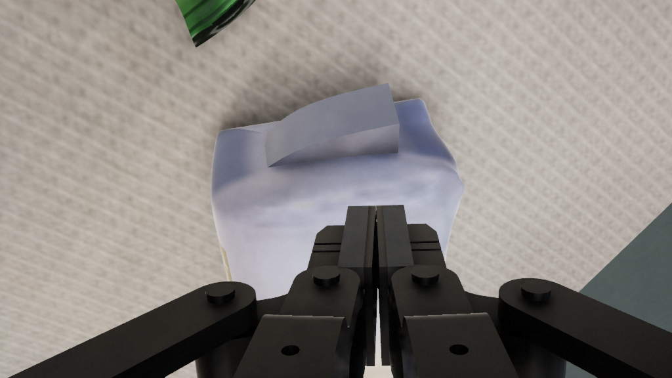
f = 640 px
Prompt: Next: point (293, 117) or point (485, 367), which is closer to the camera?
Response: Point (485, 367)

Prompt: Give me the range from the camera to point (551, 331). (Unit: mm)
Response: Approximately 97 millimetres

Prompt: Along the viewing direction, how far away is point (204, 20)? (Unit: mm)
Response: Approximately 245 millimetres

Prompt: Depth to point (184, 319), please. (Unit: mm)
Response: Approximately 104 millimetres

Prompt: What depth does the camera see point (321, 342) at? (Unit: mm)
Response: Approximately 86 millimetres

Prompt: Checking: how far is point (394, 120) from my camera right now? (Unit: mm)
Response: Approximately 247 millimetres

